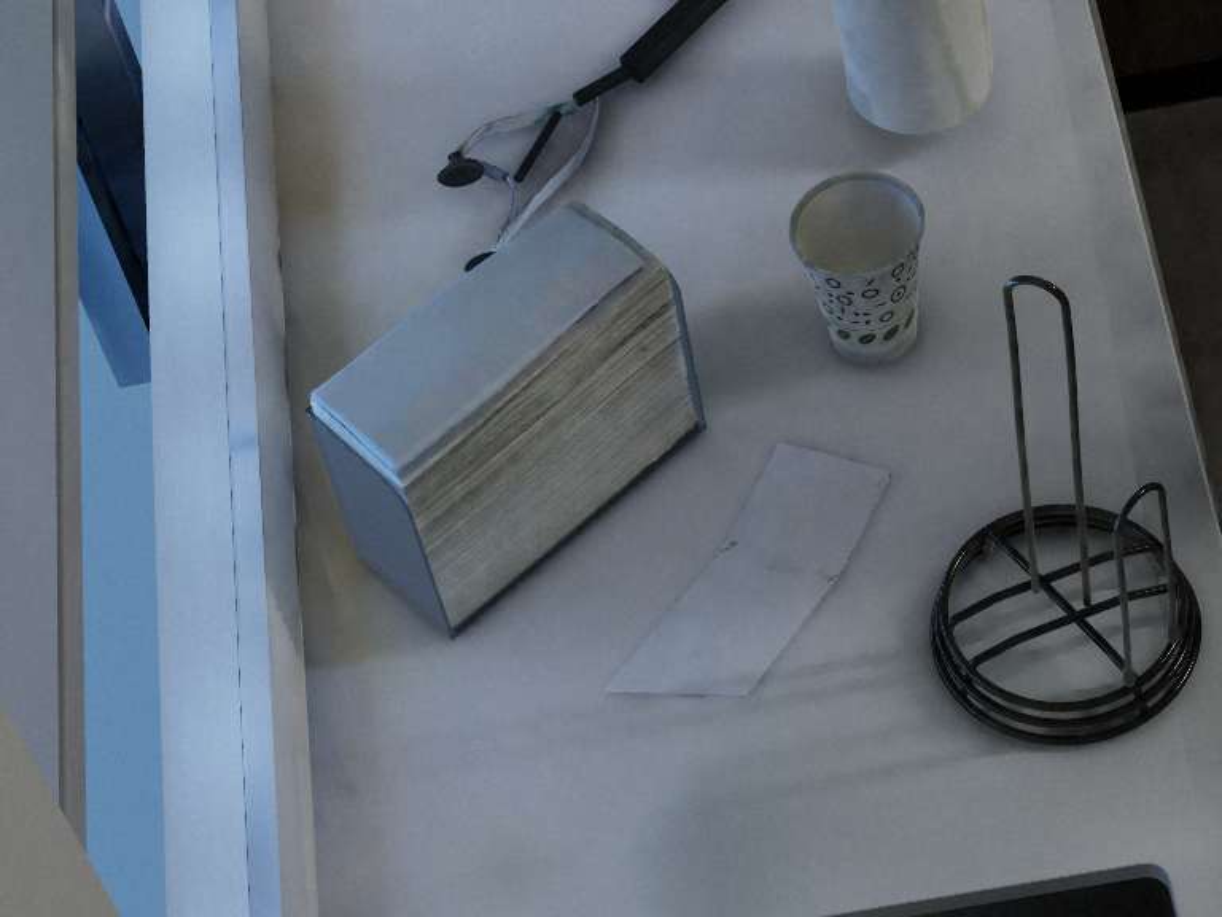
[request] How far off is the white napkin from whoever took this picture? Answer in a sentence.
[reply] The estimated depth of the white napkin from the camera is 227 cm.
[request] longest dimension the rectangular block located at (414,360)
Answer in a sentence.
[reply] In real life, the rectangular block located at (414,360) is about 21 cm long.
